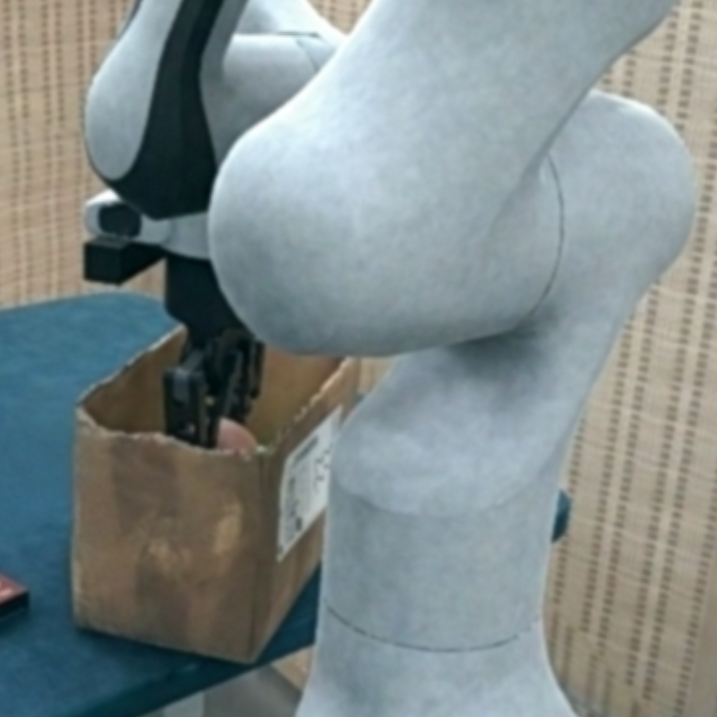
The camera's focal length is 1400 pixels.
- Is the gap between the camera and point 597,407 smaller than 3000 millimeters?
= Yes
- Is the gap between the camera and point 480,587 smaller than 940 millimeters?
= Yes
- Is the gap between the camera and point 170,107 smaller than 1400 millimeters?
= Yes
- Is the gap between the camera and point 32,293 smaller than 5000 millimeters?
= Yes
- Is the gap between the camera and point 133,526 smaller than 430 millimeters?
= No
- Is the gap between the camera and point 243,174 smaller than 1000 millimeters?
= Yes
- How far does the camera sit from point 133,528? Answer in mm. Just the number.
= 900
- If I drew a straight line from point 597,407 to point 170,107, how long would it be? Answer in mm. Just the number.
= 1052
